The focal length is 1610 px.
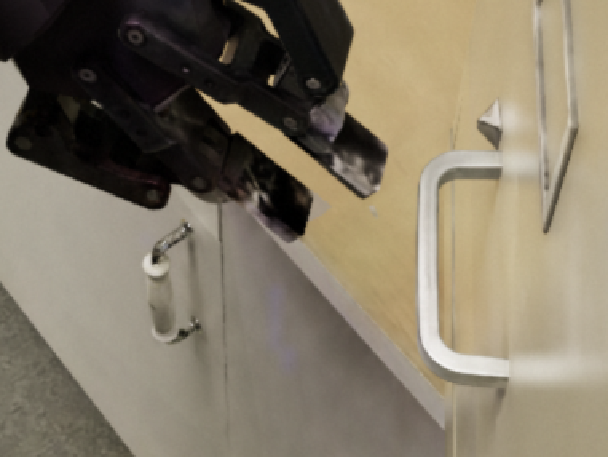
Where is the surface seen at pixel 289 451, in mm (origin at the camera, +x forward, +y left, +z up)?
(1141, 10, -157)

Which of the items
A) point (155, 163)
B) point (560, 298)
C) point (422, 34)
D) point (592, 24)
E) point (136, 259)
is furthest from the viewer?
point (136, 259)

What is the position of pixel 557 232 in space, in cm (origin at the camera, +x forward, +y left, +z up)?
(45.9, -7.2, -0.1)

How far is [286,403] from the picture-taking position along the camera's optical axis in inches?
42.78

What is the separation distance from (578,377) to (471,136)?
1.013 feet

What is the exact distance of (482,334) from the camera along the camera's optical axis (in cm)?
63.2

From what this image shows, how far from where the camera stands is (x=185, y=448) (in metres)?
1.409

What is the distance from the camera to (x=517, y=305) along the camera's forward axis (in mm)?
535

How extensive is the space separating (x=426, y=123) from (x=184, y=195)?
0.208m

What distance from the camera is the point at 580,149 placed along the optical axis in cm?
42.8

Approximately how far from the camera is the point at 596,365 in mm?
391

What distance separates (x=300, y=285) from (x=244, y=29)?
435 millimetres

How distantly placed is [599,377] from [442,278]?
442 mm

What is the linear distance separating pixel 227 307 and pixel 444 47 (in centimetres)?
26.7

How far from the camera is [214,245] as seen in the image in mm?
1035

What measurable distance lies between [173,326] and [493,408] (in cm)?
56.4

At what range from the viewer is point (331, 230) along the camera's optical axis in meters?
0.842

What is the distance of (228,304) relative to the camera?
107.5 centimetres

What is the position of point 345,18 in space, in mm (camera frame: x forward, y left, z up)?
(510, -13, 67)

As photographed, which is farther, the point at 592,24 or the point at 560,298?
the point at 560,298

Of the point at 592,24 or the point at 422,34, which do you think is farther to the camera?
the point at 422,34

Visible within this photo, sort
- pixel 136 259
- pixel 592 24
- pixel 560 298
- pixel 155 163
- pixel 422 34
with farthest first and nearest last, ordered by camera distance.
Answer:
1. pixel 136 259
2. pixel 422 34
3. pixel 155 163
4. pixel 560 298
5. pixel 592 24

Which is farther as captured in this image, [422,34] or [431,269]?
[422,34]
